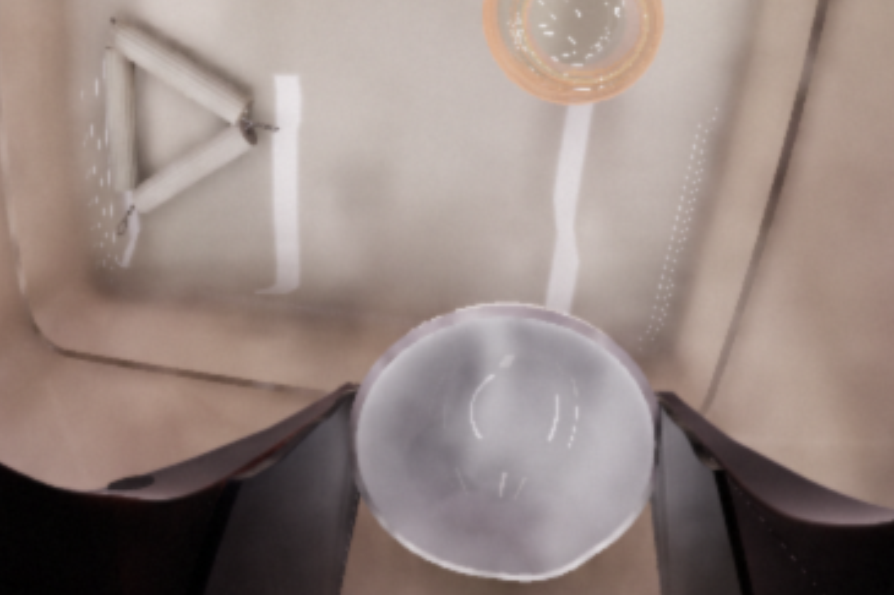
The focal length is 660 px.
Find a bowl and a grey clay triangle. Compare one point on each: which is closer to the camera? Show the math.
Bowl: pixel (442, 441), depth: about 15.3 cm
Grey clay triangle: pixel (204, 157), depth: about 20.8 cm
Comparison: 15.3 < 20.8
Closer to the camera: bowl
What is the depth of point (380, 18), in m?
0.20
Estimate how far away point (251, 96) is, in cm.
20.8
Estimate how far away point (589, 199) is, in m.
0.23
